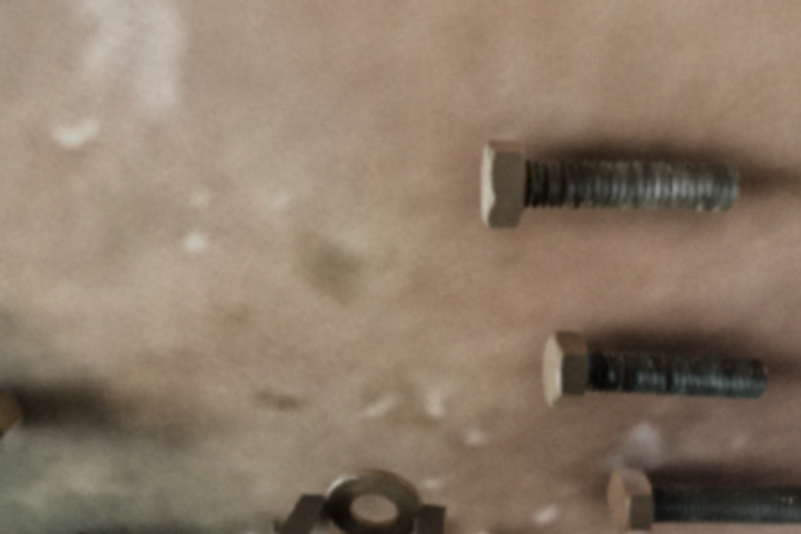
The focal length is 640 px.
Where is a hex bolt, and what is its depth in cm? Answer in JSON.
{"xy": [562, 351], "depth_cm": 13.0}
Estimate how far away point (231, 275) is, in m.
0.142
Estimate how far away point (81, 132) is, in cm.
12.9
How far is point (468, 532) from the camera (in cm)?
17.5
